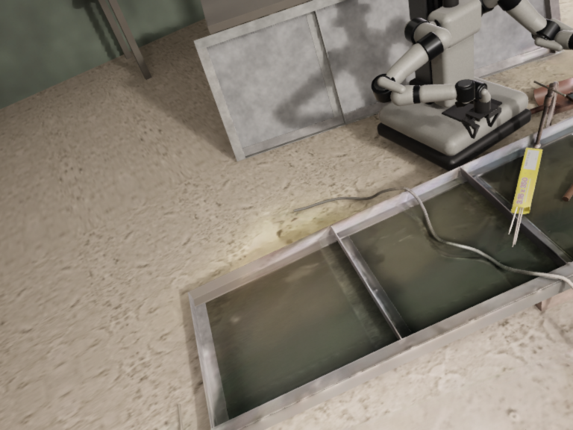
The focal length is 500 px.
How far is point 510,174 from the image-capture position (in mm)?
1906

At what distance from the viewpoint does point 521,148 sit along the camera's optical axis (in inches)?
77.90

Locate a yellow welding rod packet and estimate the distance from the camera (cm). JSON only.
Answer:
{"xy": [524, 191], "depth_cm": 176.4}

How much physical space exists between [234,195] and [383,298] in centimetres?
103.4

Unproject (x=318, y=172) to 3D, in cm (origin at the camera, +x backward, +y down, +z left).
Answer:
(-240.0, -20.8, -15.7)

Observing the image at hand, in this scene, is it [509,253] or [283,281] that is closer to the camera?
[509,253]

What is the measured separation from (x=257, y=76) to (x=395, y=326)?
4.999 ft

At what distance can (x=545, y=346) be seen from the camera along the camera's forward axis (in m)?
1.47

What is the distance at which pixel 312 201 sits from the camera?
2244 mm

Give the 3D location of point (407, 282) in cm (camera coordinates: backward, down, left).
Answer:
(-168.9, 23.0, -41.4)

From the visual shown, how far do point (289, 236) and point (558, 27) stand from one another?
1.34m

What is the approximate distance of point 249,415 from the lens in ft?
4.82

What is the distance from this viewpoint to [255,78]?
100.28 inches

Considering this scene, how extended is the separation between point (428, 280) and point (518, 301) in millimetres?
297

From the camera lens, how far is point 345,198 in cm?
219.0

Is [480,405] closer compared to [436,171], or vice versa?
[480,405]

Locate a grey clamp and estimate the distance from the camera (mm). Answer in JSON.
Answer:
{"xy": [548, 101], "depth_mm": 1791}

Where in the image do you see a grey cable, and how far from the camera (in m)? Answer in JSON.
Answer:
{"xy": [481, 254], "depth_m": 1.660}

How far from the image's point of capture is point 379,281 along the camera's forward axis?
1.73 m

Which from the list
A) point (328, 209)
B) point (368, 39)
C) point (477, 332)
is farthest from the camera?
point (368, 39)
